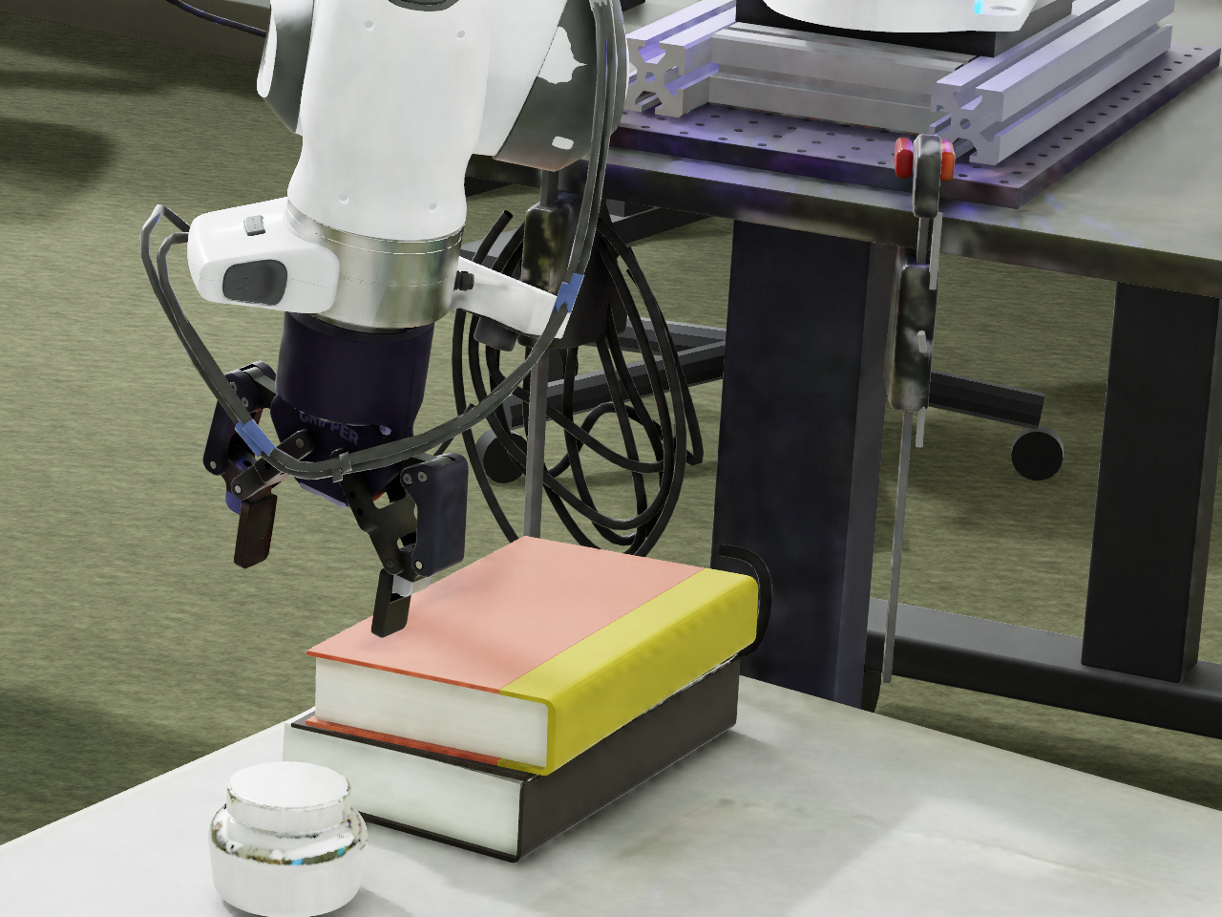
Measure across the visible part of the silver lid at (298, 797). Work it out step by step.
Real size ≈ 6.3 cm
Endpoints: (226, 797), (351, 797)
Size in the image = 351 − 226 = 125 px
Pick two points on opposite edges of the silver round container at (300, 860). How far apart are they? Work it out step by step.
Real size ≈ 7.8 cm
Endpoints: (210, 859), (364, 861)
Size in the image = √((364 − 210)² + (861 − 859)²) = 154 px
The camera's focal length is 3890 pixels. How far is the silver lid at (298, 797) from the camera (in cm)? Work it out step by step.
Distance from the camera = focal length × real size ÷ size in the image = 3890 × 6.3 ÷ 125 = 196.1 cm
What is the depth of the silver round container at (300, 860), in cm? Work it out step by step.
Distance from the camera = focal length × real size ÷ size in the image = 3890 × 7.8 ÷ 154 = 197.0 cm
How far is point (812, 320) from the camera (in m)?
2.401
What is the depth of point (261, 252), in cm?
187.4
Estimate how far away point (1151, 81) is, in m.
2.559
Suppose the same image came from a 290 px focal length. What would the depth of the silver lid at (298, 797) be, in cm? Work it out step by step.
Distance from the camera = focal length × real size ÷ size in the image = 290 × 6.3 ÷ 125 = 14.6 cm
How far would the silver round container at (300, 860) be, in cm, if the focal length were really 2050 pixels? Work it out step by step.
Distance from the camera = focal length × real size ÷ size in the image = 2050 × 7.8 ÷ 154 = 103.8 cm
